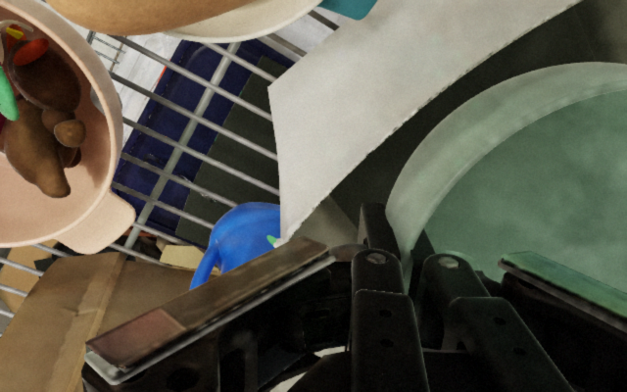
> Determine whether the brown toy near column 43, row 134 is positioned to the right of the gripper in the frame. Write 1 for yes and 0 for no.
0
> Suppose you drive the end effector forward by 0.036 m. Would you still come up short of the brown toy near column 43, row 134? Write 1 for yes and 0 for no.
1
